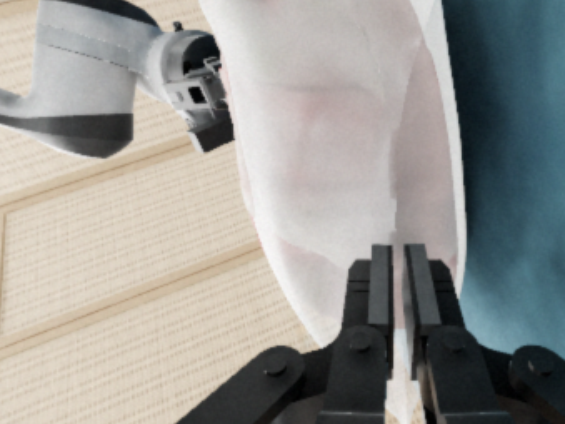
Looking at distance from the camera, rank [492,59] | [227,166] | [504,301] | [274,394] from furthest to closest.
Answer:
1. [227,166]
2. [504,301]
3. [492,59]
4. [274,394]

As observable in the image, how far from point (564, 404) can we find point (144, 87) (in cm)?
57.3

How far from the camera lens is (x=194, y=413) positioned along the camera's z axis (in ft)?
0.264

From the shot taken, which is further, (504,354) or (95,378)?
(95,378)

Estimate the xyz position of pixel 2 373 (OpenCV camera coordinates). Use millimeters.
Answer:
(-677, 413, 1186)

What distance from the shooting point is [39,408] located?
3.586 feet

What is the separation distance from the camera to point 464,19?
117 mm

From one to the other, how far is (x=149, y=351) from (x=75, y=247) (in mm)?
452

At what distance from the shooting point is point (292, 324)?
1017 mm

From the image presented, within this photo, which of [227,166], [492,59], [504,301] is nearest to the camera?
[492,59]

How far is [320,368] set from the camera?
8.9cm

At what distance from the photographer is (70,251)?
1361 millimetres

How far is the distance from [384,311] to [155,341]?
1.112 m

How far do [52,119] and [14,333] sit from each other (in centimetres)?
97.1

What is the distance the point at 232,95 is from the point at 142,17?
1.426 feet

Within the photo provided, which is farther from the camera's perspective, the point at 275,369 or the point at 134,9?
the point at 134,9

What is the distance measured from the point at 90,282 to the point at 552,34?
4.449 feet

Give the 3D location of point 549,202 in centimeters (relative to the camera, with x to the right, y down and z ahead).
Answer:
(8.0, -0.3, 10.1)

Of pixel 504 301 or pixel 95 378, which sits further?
pixel 95 378

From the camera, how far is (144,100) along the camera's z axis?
1.430 meters

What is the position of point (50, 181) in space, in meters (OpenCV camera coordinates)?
(-0.708, -0.095, 1.493)

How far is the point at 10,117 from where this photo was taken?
1.654 ft

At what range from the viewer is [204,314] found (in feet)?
3.660
